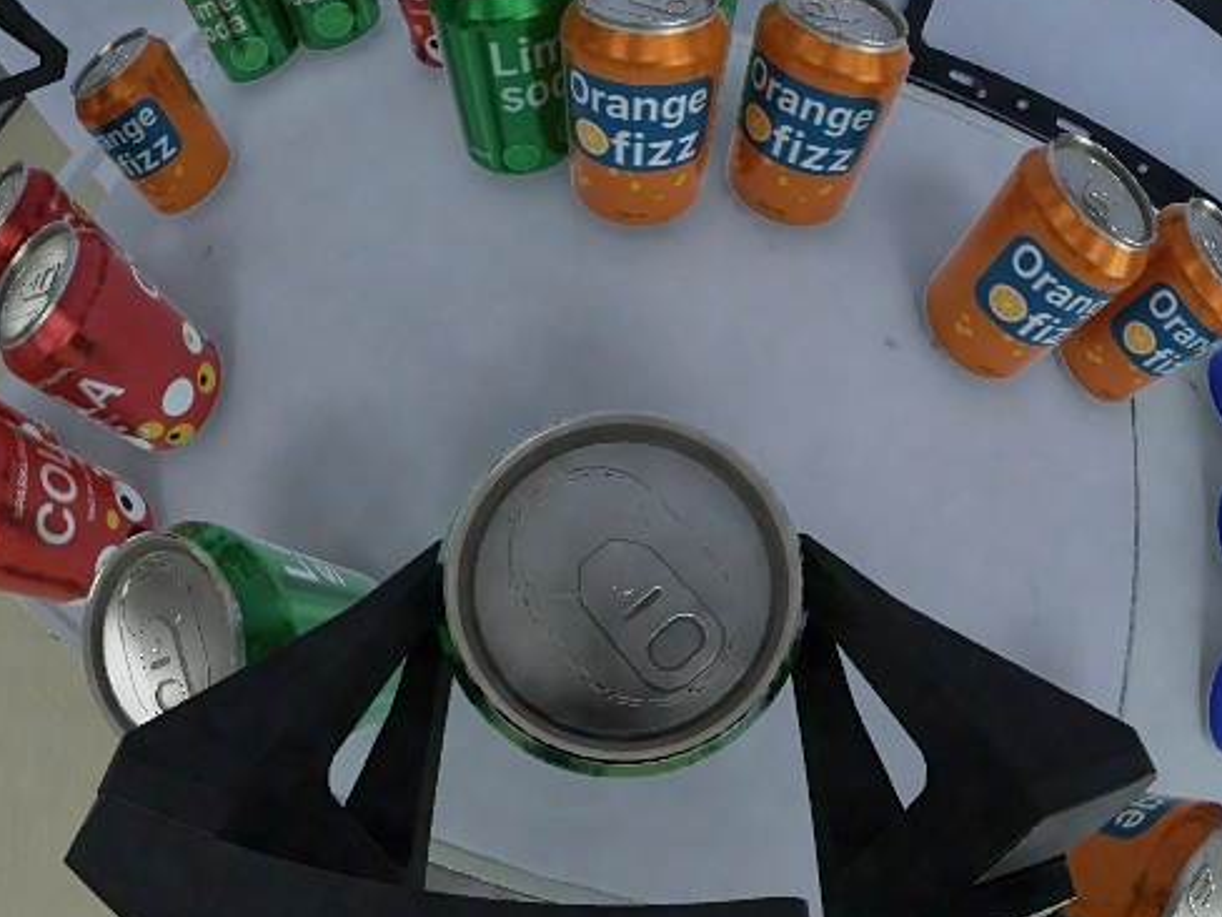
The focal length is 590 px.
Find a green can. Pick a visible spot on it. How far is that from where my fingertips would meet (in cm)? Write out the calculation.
Where the fingertips would meet: at (621, 563), depth ≈ 11.5 cm
Green can: at (569, 575), depth ≈ 8.8 cm
Ahead = object depth − fingertip depth = 8.8 − 11.5 = -2.7 cm
Right of the fingertips ≈ -0.8 cm
Down from the fingertips ≈ -0.4 cm
Distance = √(ahead² + right² + down²) = √((-2.7)² + (-0.8)² + (-0.4)²) = 2.8 cm
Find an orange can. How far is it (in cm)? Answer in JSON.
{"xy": [138, 136], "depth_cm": 21.1}
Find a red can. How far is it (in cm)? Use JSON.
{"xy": [38, 517], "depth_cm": 13.9}
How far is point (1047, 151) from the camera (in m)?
0.162
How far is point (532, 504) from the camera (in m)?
0.092
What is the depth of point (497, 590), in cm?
8.7
